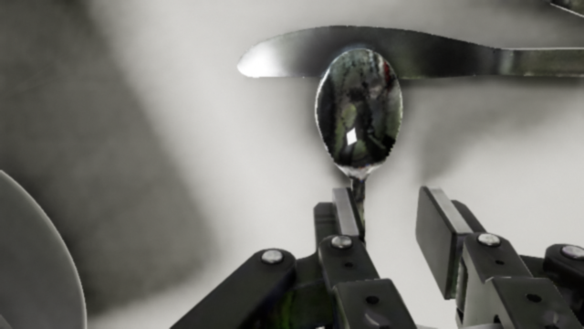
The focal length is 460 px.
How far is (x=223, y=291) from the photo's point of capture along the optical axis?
102 millimetres

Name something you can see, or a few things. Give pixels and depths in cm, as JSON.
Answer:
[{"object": "silver knife", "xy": [284, 58], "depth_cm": 16.7}, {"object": "silver spoon", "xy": [357, 91], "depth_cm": 16.2}]

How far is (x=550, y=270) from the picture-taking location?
113 millimetres

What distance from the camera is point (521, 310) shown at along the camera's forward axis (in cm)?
8.7

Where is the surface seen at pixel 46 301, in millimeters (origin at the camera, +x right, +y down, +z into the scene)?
(-87, 48, 163)

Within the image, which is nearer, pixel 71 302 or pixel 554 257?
pixel 554 257

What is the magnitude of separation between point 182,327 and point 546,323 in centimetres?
6.8

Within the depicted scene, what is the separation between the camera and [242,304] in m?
0.098

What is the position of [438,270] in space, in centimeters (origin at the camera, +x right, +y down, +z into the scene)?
(4.5, 3.2, 14.1)

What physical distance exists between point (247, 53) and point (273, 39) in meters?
0.011

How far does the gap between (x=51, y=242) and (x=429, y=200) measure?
14.1 centimetres

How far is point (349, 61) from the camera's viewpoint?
16.2 cm

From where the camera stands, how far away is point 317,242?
13.3cm

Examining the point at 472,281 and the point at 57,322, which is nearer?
the point at 472,281

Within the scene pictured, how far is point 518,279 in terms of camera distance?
0.096 metres

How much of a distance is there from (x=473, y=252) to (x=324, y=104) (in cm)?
7.6

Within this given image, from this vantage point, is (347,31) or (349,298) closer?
(349,298)

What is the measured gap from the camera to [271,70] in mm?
169
